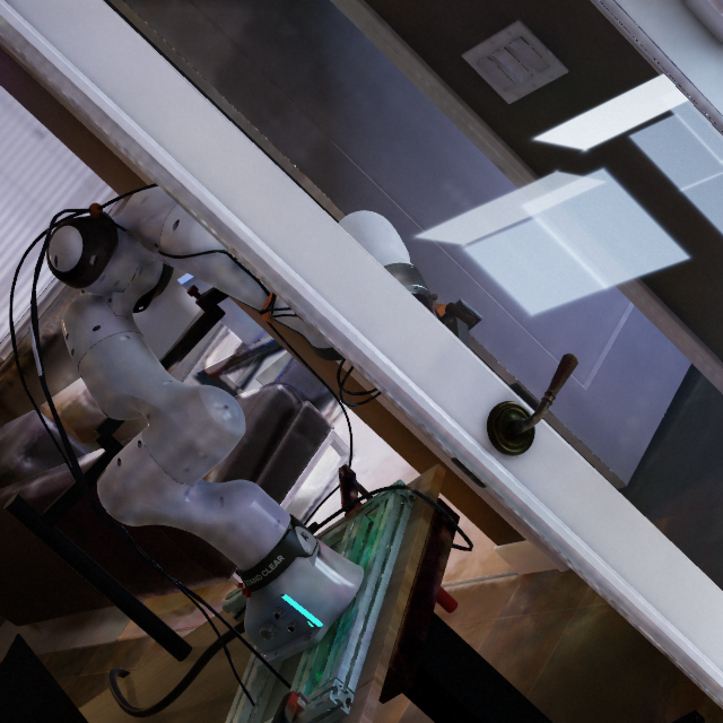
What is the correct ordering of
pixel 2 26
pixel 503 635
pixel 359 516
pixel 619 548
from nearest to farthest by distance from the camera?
1. pixel 2 26
2. pixel 619 548
3. pixel 359 516
4. pixel 503 635

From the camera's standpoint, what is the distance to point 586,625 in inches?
152.98

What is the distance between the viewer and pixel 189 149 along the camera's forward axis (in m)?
2.134

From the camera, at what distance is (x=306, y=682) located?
8.671ft

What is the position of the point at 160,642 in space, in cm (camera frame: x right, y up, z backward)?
(-34.4, -48.2, -320.5)

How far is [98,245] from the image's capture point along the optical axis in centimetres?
270.6

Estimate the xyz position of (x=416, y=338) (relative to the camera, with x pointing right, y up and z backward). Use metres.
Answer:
(0.066, 0.028, -2.239)

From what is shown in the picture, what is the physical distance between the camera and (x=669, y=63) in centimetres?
253.2

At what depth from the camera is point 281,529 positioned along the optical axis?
270.9 cm

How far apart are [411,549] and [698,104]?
2.578 feet

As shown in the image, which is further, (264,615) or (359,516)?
(359,516)

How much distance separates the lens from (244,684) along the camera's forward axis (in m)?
2.815

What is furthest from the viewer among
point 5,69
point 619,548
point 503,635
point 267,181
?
point 503,635

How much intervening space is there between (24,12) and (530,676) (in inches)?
88.45

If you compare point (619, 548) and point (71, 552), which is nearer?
point (619, 548)

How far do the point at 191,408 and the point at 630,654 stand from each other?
4.527 feet

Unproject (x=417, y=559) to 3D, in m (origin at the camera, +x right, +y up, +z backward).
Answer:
(0.084, -0.298, -2.807)

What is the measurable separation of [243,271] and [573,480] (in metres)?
0.639

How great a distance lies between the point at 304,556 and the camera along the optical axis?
2716 millimetres

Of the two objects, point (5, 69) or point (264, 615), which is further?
point (5, 69)

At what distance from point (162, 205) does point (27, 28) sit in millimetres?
674

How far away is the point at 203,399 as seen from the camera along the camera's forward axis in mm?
2636

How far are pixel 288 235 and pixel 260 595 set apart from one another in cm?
74.7
